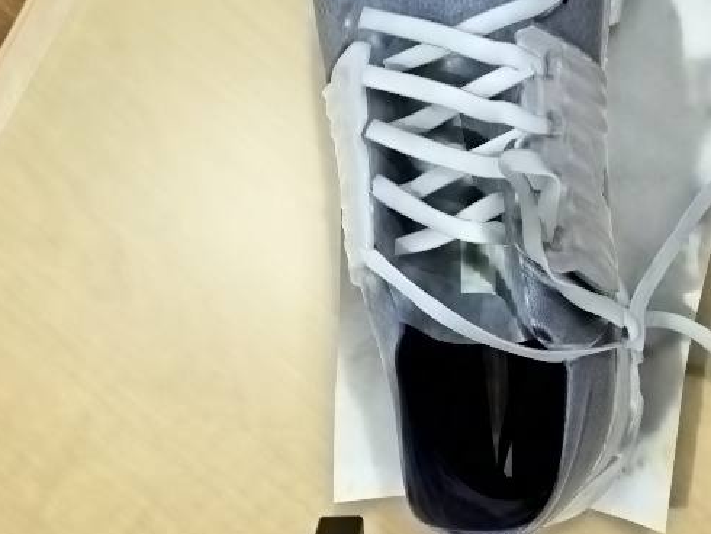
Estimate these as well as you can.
Input: distance from camera to the point at (559, 90) (cm)? Just the number.
Output: 25.3
Input: Of the point at (338, 478) and the point at (325, 31), which has the smaller depth?
Output: point at (325, 31)
Input: Please tell me whether the point at (164, 35) or the point at (436, 86) is farther from the camera.
Output: point at (164, 35)
Input: Tell me how far into the scene the point at (575, 530) sits, measured from the camera. Use cm. Just the number.
Output: 36.3
